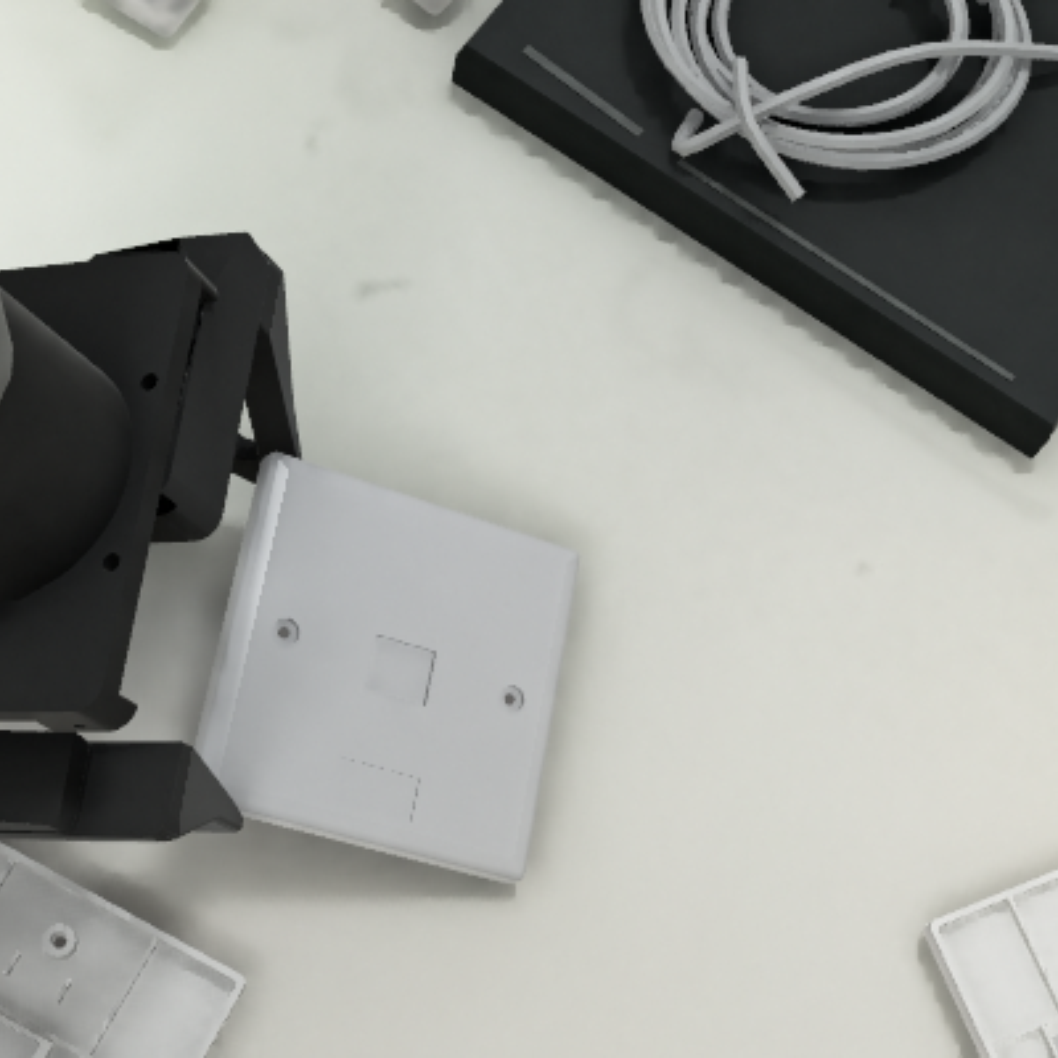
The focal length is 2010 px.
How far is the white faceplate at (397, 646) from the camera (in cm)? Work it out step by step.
True size ≈ 8.8 cm
Opposite edges: (351, 843), (431, 502)
Apparent size = √((431 − 351)² + (843 − 502)²) = 350 px
Distance from the camera = focal length × true size / apparent size = 2010 × 8.8 / 350 = 50.5 cm
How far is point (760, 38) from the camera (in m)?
0.593
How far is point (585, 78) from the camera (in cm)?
58.0
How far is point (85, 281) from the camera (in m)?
0.430
